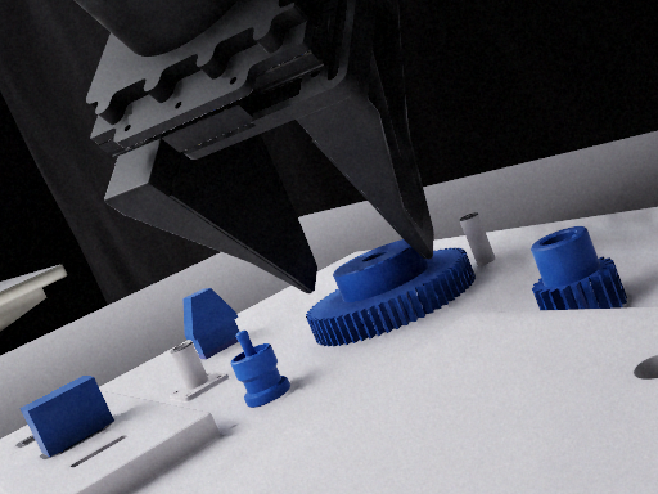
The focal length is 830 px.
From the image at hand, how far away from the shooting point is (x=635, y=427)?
11.5 centimetres

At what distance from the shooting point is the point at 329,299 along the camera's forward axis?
31.3cm

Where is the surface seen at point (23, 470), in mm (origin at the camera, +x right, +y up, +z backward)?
(-91, -67, -266)

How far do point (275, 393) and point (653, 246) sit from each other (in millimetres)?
122

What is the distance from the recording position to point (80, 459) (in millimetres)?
250

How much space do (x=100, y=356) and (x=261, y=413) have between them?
0.29m

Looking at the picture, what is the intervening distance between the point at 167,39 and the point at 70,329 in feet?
1.73

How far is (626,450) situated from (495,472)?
0.066 ft

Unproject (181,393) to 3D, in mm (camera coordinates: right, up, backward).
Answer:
(-51, -51, -305)

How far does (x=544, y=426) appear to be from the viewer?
5.04 inches

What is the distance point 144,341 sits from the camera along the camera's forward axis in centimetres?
50.4

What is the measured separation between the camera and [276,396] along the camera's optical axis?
253mm

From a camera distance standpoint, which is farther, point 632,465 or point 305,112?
point 305,112

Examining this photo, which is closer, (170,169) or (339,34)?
(339,34)

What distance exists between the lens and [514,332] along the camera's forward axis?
0.18 metres

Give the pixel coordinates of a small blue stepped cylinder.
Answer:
(258, 359)

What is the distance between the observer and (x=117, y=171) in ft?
0.90

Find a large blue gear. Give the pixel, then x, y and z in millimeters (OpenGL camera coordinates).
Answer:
(379, 292), at (18, -16, -285)

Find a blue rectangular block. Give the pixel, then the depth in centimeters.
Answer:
(68,425), 26.8 centimeters

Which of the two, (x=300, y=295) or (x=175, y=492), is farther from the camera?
(x=300, y=295)

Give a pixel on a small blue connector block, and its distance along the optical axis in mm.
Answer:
[203, 328], 349 mm
